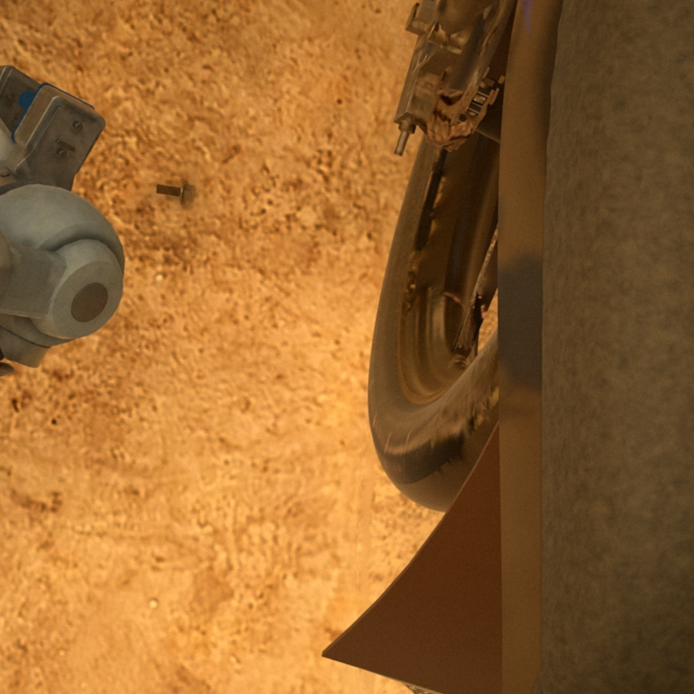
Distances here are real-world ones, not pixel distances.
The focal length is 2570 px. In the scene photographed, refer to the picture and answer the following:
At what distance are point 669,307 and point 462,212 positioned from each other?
2.488 feet

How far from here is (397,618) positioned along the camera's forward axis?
1.292 m

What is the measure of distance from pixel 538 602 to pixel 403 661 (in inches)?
11.03

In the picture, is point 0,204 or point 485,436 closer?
point 485,436

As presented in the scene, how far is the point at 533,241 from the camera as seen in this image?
3.647ft

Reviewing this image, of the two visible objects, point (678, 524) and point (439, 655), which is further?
point (439, 655)

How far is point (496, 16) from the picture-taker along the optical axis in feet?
5.163

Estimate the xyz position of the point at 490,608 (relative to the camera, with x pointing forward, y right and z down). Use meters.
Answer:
(1.270, 0.071, 0.129)

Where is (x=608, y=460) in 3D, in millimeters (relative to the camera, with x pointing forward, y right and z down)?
(1029, 105, 46)

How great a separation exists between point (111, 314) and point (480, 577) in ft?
1.285

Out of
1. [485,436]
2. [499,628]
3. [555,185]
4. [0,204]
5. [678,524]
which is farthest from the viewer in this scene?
[0,204]

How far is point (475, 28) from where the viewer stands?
1620 mm

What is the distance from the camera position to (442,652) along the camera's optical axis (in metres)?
1.316

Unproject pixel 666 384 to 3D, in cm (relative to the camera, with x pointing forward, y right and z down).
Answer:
(102.7, 12.8, 1.5)

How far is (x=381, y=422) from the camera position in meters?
1.644

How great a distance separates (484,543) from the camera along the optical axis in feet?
4.044

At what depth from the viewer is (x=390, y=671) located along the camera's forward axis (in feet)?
4.429

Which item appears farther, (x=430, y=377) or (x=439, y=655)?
(x=430, y=377)

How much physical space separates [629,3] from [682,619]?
0.260m

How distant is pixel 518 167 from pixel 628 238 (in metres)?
0.105

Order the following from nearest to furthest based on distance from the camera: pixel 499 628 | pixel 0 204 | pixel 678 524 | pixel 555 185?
pixel 678 524, pixel 555 185, pixel 499 628, pixel 0 204

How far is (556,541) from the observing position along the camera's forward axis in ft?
3.456

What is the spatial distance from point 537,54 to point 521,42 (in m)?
0.024
